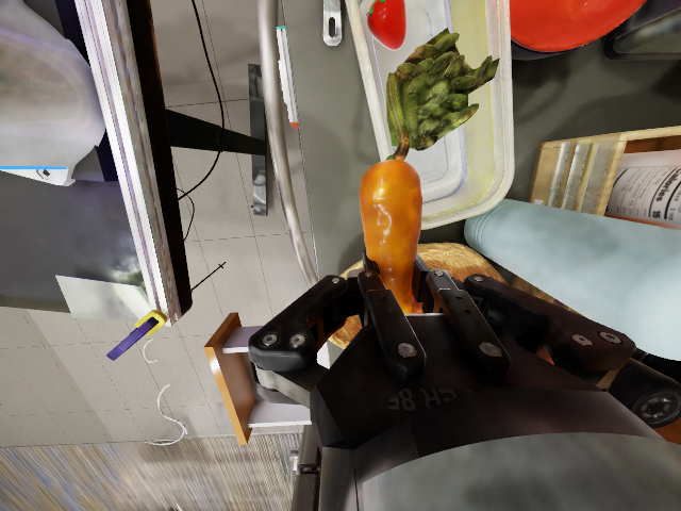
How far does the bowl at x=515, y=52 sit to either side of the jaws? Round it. right by 13 centimeters
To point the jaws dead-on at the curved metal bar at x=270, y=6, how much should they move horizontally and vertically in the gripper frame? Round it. left by 13 centimeters, then up by 24 centimeters
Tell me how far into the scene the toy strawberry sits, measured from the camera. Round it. 21 centimeters
